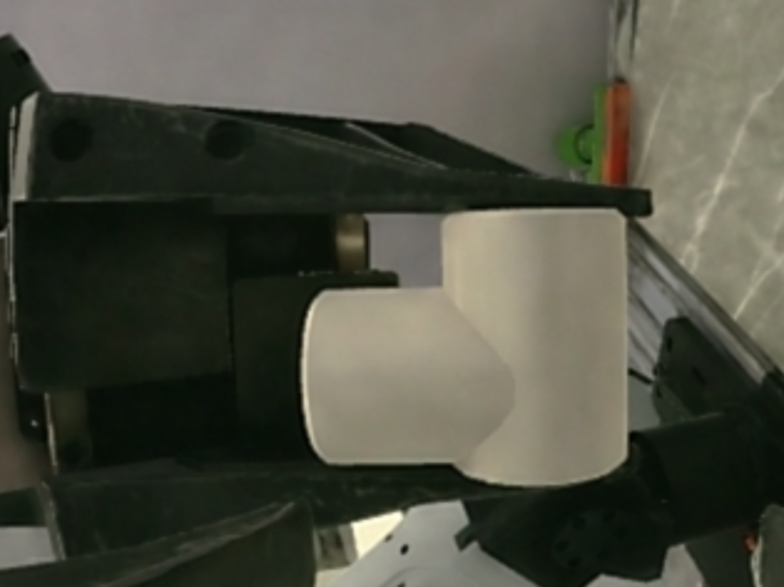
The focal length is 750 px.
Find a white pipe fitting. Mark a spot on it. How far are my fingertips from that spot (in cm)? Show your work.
Where the fingertips would meet: at (537, 499), depth ≈ 10.2 cm
White pipe fitting: at (461, 399), depth ≈ 12.3 cm
Forward = object depth - fingertip depth = 12.3 - 10.2 = 2.1 cm
Right of the fingertips ≈ -1.2 cm
Down from the fingertips ≈ -1.1 cm
Straight-line distance = √(forward² + right² + down²) = √(2.1² + (-1.2)² + (-1.1)²) = 2.7 cm
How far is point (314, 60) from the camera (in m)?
0.491
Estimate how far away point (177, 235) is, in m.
0.154
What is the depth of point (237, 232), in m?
0.177
